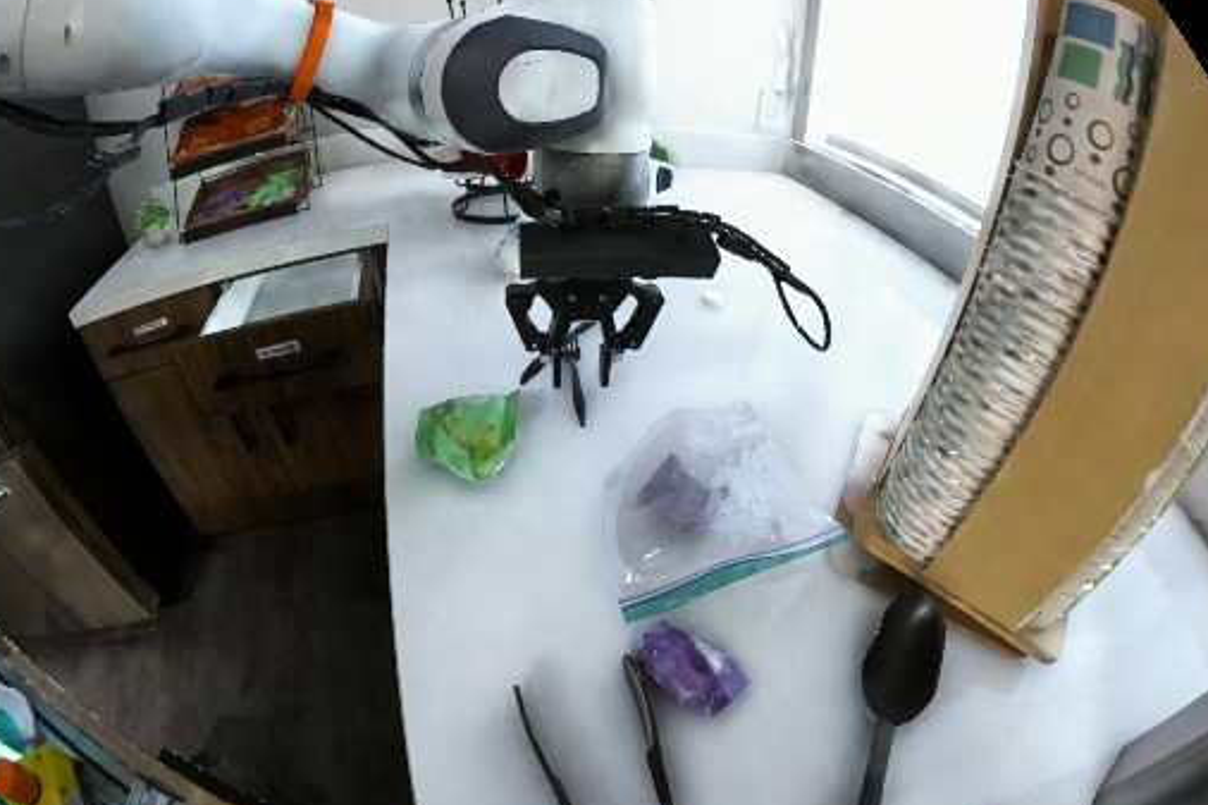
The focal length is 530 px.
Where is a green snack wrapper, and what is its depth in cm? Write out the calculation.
Position in the image: (488, 438)
Edge pixels: (415, 434), (515, 434)
Apparent size = 515 − 415 = 100 px
Real size ≈ 8.6 cm
Distance from the camera = focal length × real size ÷ apparent size = 530 × 8.6 ÷ 100 = 45.6 cm
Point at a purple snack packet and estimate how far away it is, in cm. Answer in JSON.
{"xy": [707, 670], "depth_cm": 29.0}
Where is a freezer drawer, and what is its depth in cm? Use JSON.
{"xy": [20, 536], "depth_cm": 80.0}
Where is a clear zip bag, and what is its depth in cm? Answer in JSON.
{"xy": [683, 493], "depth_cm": 36.1}
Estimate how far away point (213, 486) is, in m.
1.21
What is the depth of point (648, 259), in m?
0.32
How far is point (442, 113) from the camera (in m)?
0.25
